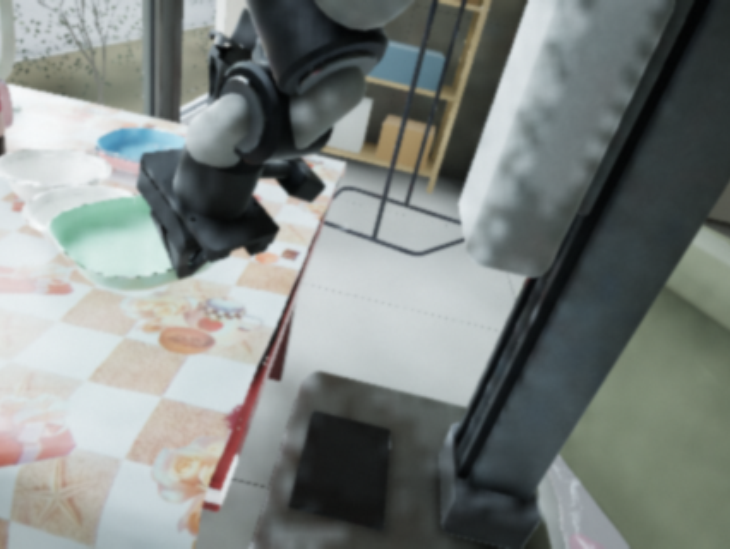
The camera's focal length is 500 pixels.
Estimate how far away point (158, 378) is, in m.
0.447
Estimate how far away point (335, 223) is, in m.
2.064
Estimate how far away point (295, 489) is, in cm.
78.2
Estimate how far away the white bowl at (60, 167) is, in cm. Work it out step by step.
Physical size ≈ 13.2 cm
Edge pixels: (5, 180), (99, 157)
Size in the image = √((99 − 5)² + (180 − 157)²) = 97 px
Distance from the camera = focal length × physical size ÷ size in the image = 500 × 13.2 ÷ 97 = 68.0 cm
